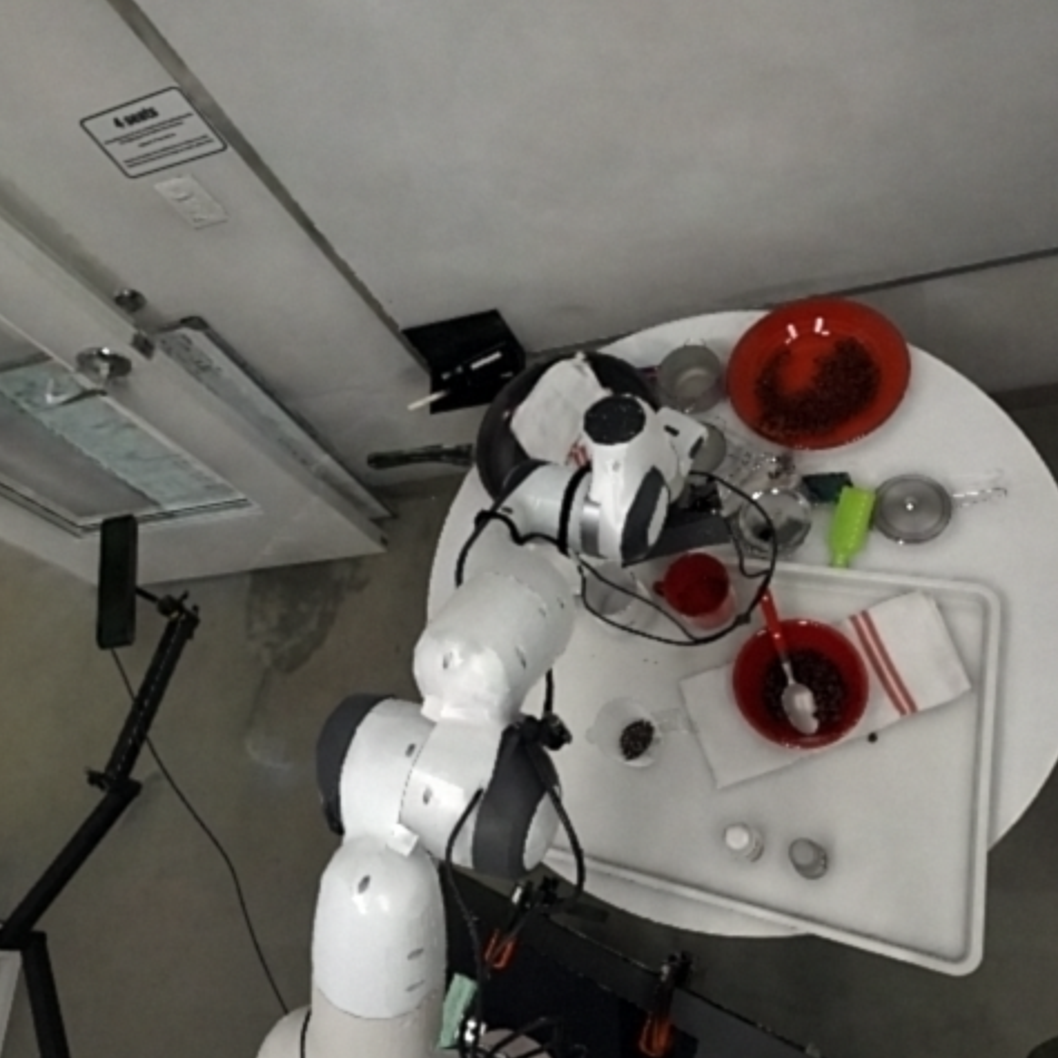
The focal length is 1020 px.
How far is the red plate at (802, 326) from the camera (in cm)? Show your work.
True span ≈ 26.0 cm
Edges: (726, 374), (910, 374)
Span in pixels = 910 - 726 = 184 px
Depth = focal length × true span / span in pixels = 1020 × 26.0 / 184 = 144.1 cm
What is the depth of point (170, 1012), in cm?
225.6
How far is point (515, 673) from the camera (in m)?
0.850
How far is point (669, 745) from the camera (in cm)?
137.4
